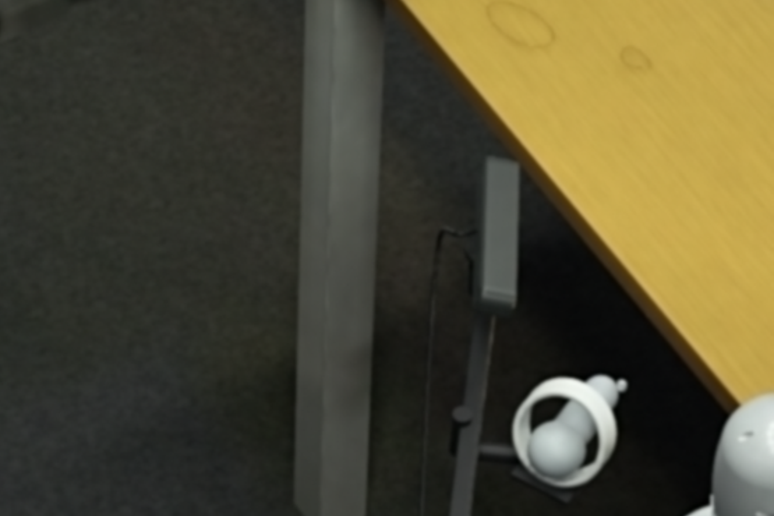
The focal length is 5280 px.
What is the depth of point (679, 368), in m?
6.307
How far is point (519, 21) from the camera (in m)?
5.283
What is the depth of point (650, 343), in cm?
633.3
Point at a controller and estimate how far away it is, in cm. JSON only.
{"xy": [587, 410], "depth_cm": 468.3}
